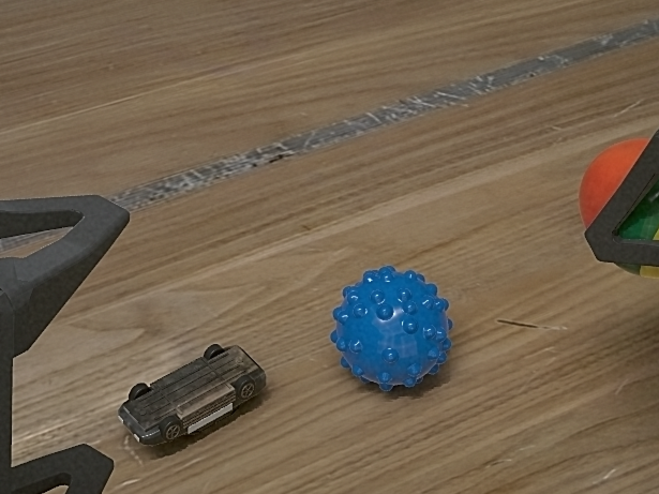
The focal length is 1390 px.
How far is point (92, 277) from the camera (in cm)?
76.4
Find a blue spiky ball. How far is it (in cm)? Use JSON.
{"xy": [406, 327], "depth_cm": 68.0}
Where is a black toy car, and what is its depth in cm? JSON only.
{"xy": [182, 405], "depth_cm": 66.6}
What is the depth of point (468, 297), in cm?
77.2
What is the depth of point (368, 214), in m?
0.821
